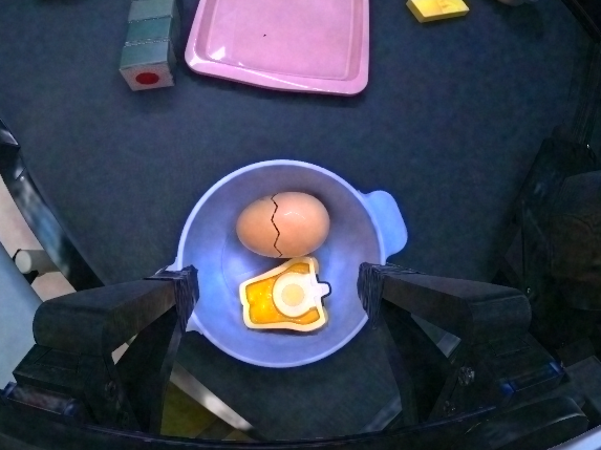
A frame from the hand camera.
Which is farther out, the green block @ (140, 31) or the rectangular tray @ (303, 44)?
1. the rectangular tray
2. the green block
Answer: 1.
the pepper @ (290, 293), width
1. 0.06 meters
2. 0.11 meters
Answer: 1.
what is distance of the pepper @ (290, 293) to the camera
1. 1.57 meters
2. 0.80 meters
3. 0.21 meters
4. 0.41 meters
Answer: 3.
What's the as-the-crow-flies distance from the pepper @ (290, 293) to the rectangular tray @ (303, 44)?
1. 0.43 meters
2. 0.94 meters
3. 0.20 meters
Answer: 3.
